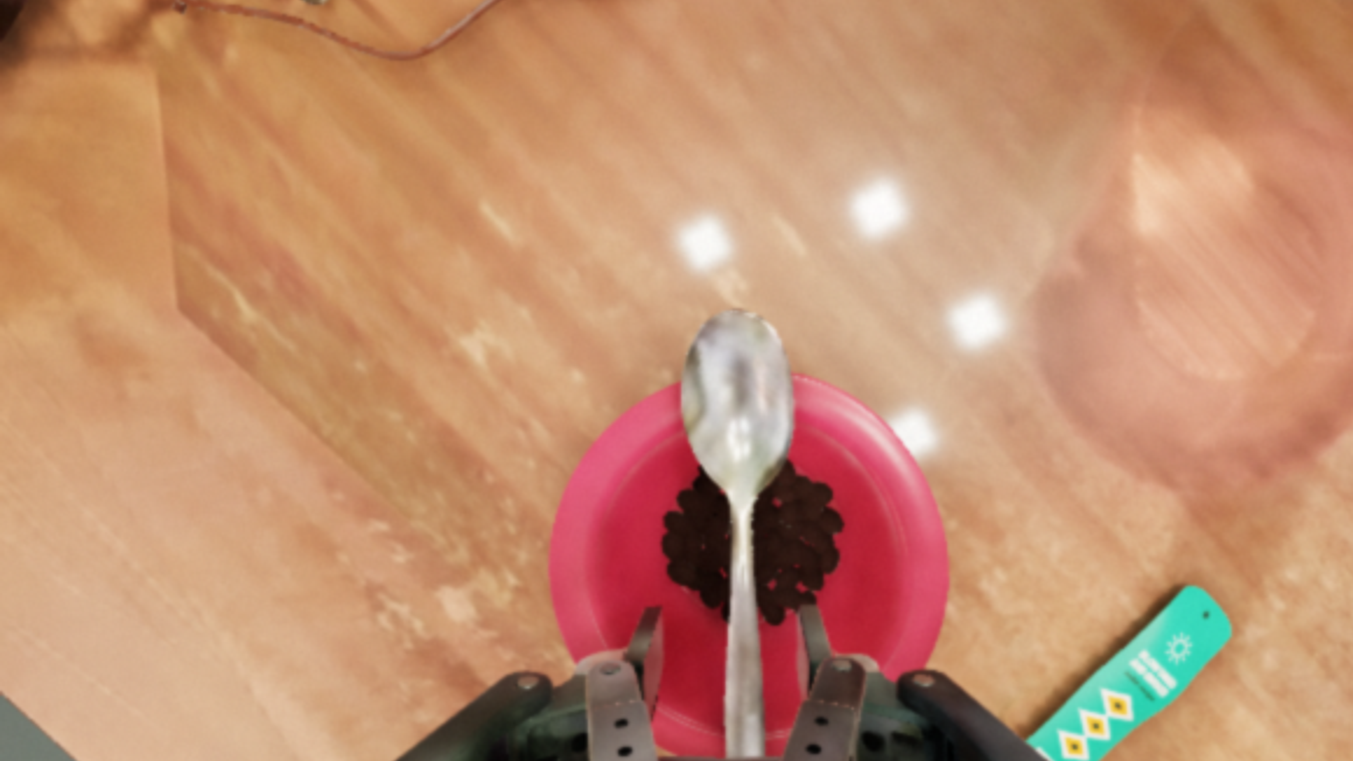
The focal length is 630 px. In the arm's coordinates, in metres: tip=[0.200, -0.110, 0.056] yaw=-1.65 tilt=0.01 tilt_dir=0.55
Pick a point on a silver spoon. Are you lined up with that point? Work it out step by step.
Silver spoon: pixel (754, 374)
Where the gripper would land: (732, 604)
Offset right in the picture ≈ 0.008 m
Offset up in the picture ≈ 0.081 m
Picture right, in the arm's axes = (cos(yaw), sin(yaw)) = (cos(-1.65), sin(-1.65)) = (-0.079, -0.997)
Picture up, in the arm's axes = (-sin(yaw), cos(yaw)) = (0.997, -0.079)
Move = offset right × picture right + offset up × picture up = 0.008 × (-0.079, -0.997) + 0.081 × (0.997, -0.079) = (0.080, -0.014) m
Target = tip + move = (0.200, -0.110) + (0.080, -0.014) = (0.280, -0.124) m
Length of the move = √(0.080² + (-0.014)²) = 0.081 m
Lined up (within 0.02 m)? 0.081 ≥ 0.02, so no
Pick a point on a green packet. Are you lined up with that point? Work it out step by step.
Green packet: pixel (1106, 713)
Where the gripper would land: (732, 604)
Offset right in the picture ≈ 0.164 m
Offset up in the picture ≈ -0.070 m
Picture right, in the arm's axes = (cos(yaw), sin(yaw)) = (cos(-1.65), sin(-1.65)) = (-0.079, -0.997)
Picture up, in the arm's axes = (-sin(yaw), cos(yaw)) = (0.997, -0.079)
Move = offset right × picture right + offset up × picture up = 0.164 × (-0.079, -0.997) + (-0.070) × (0.997, -0.079) = (-0.083, -0.158) m
Target = tip + move = (0.200, -0.110) + (-0.083, -0.158) = (0.117, -0.268) m
Length of the move = √((-0.083)² + (-0.158)²) = 0.178 m
Lined up (within 0.02 m)? 0.178 ≥ 0.02, so no
